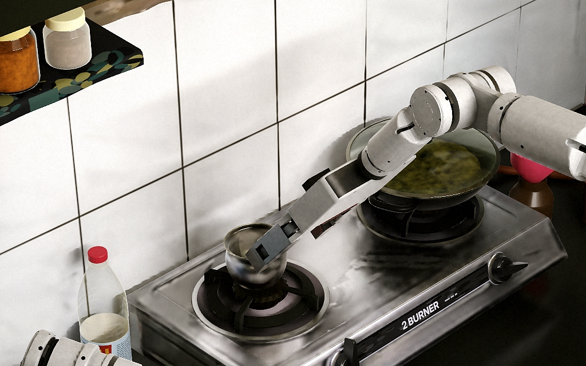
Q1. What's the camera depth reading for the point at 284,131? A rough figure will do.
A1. About 2.7m

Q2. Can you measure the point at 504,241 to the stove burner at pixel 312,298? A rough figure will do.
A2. About 0.4m

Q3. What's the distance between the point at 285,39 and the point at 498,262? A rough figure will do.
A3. About 0.5m

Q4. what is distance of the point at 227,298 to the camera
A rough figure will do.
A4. About 2.5m

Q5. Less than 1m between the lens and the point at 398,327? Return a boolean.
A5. False

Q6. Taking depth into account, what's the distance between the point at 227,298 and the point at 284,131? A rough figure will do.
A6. About 0.3m

